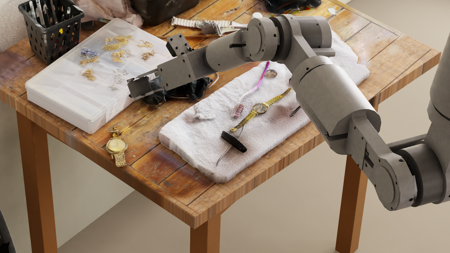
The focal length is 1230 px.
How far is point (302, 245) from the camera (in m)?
3.190
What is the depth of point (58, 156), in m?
2.975
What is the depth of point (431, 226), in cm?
325.9
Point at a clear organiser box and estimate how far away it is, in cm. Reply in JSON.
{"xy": [61, 78], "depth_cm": 251.5}
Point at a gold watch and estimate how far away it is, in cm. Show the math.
Position in the image: (120, 147)
Edges: (106, 147), (127, 147)
Span in pixels = 127 - 106 = 21 px
Physical span ≈ 4.2 cm
Depth = focal length * physical span / span in pixels = 1230 * 4.2 / 21 = 246.0 cm
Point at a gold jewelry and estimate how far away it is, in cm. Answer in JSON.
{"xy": [124, 40], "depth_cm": 261.5}
